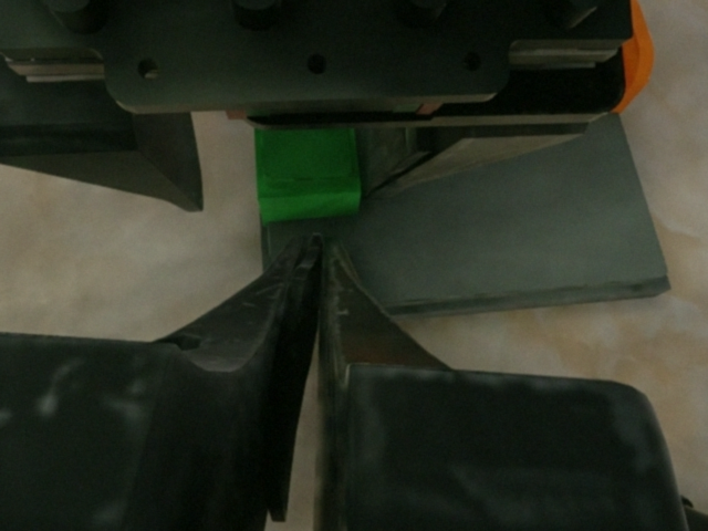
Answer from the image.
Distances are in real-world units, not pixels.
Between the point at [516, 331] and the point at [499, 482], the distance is 15 centimetres.
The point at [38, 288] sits 17 centimetres from the camera.
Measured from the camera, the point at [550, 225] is 17 centimetres away.
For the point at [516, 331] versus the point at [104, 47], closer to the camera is the point at [104, 47].
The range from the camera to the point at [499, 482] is 3 centimetres.
